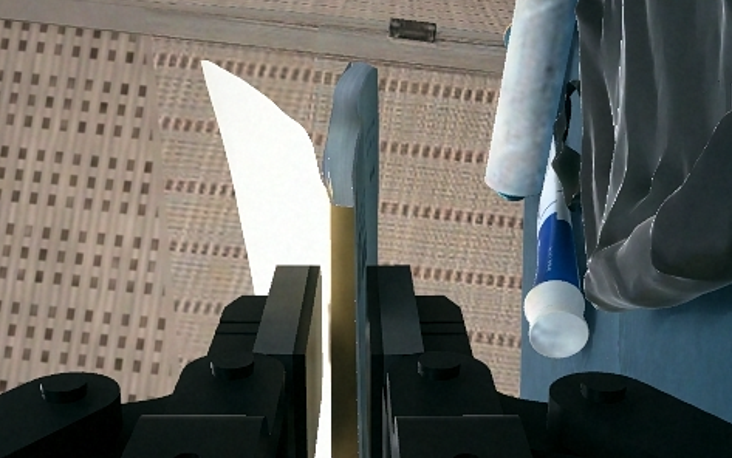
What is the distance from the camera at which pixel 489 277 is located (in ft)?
3.548

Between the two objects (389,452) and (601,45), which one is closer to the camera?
(389,452)

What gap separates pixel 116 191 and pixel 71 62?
0.133 metres

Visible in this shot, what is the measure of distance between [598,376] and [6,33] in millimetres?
1060

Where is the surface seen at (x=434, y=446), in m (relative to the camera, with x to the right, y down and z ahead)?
(0.006, 0.020, 0.105)

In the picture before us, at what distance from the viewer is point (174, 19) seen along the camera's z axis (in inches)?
43.50

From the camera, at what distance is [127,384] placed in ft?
3.451

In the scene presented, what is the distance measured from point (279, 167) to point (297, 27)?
35.12 inches

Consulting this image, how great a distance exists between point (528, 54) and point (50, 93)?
0.495 metres

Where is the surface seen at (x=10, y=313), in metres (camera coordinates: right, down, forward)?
(-0.329, 0.078, 1.058)

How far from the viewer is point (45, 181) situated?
3.540 feet

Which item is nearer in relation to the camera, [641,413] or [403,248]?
[641,413]

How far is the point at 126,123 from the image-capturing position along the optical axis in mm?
1092

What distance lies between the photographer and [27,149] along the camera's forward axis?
108.3cm

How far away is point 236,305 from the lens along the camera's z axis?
0.167m

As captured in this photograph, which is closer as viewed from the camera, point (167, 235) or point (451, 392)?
point (451, 392)

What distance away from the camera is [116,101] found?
109.5 centimetres
